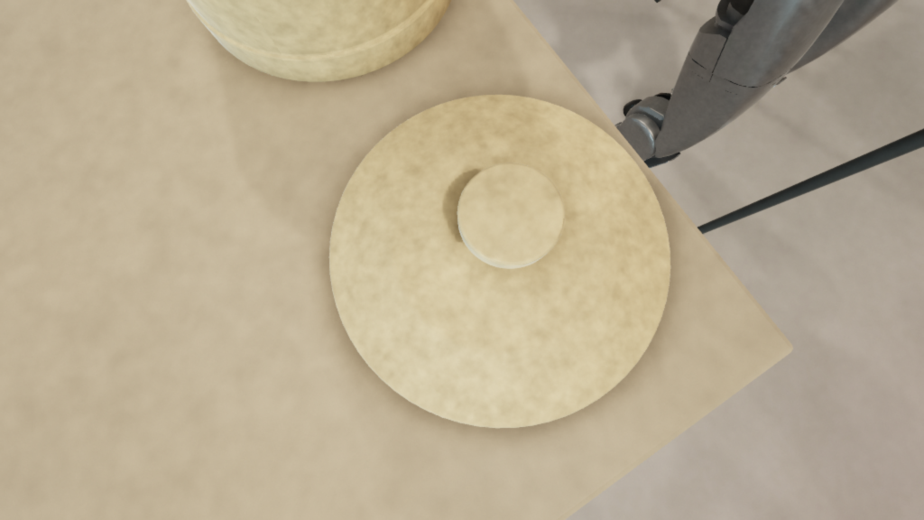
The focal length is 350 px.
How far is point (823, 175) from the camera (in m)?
0.42
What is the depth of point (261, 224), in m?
0.15
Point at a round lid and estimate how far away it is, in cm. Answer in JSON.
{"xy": [485, 273], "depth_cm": 12.3}
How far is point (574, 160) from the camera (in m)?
0.14
